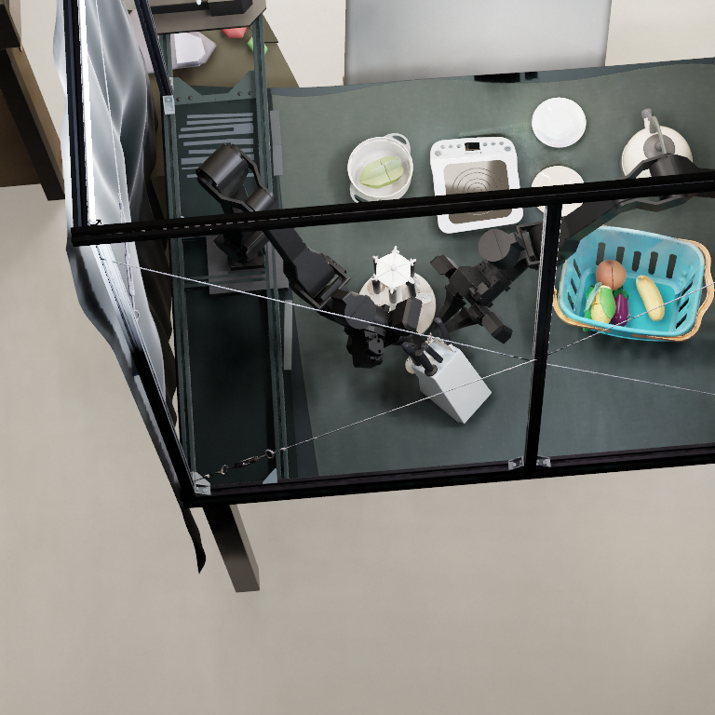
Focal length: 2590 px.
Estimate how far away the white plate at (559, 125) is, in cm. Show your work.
Real span: about 9.7 cm
Edge pixels: (531, 122), (585, 122)
Span in pixels = 585 - 531 = 54 px
Depth = focal length * real span / span in pixels = 2590 * 9.7 / 54 = 465.2 cm
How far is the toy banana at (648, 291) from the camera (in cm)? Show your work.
Real span: about 8.5 cm
Edge pixels: (641, 275), (660, 319)
Span in pixels = sqrt((660 - 641)^2 + (319 - 275)^2) = 48 px
Depth = focal length * real span / span in pixels = 2590 * 8.5 / 48 = 458.6 cm
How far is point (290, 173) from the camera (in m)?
4.700
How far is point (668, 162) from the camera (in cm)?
430.2
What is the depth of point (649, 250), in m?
4.536
